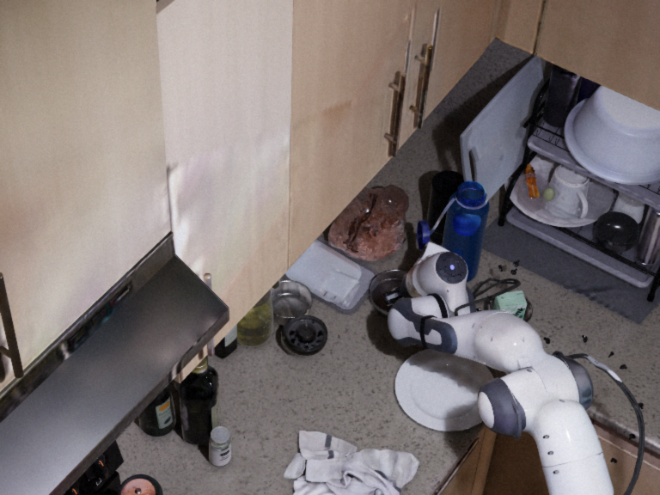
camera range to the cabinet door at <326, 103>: 7.4 feet
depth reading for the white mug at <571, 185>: 10.4 feet
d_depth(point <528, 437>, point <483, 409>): 2.5 feet
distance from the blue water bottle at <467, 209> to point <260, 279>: 2.6 feet
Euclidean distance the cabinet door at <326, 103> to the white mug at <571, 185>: 3.5 feet
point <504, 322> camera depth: 8.3 feet
